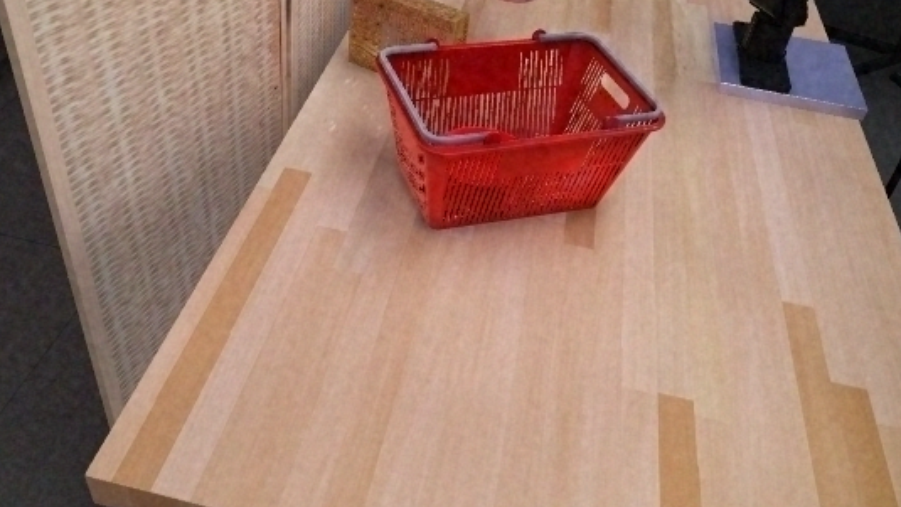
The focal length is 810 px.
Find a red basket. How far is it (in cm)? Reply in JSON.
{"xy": [416, 169], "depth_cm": 88.6}
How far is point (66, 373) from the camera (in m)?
1.67
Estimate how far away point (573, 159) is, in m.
0.87
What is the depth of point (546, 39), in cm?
97.1
